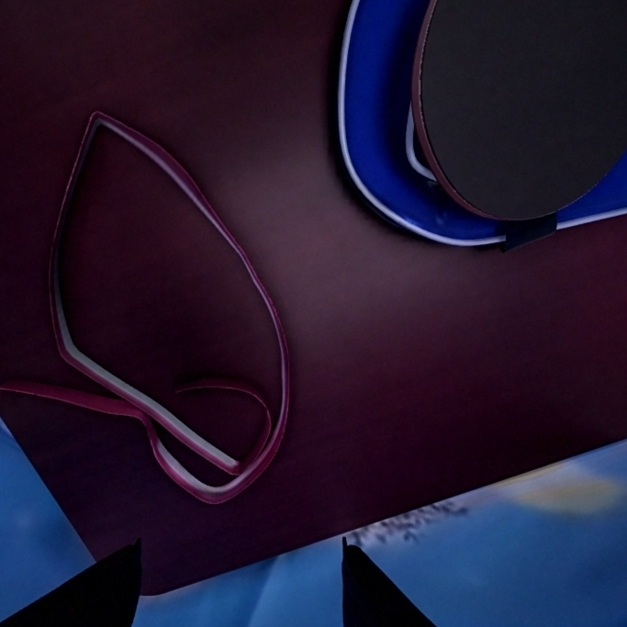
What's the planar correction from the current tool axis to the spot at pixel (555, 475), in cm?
Aligning the claw with the spot at pixel (555, 475) in gripper coordinates takes 25.7 cm right and 8.5 cm down.

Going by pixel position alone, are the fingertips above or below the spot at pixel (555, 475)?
In the image, the fingertips are below the spot at pixel (555, 475).

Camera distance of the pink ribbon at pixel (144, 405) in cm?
Depth: 25.8 cm.

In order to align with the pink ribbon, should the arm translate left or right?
left

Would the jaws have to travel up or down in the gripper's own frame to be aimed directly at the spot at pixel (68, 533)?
For pointing at the spot at pixel (68, 533), the required vertical shift in the tool frame is down.

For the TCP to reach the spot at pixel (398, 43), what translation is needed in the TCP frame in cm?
8.4 cm right, 22.5 cm up and 11.0 cm forward in the hand's frame.

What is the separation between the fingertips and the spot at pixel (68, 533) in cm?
Close to 36.6 cm.

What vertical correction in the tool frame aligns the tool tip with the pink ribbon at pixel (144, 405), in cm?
The up/down move of the end effector in its own frame that lines it up with the pink ribbon at pixel (144, 405) is 1.6 cm down.

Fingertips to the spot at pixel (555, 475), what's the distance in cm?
33.2 cm.

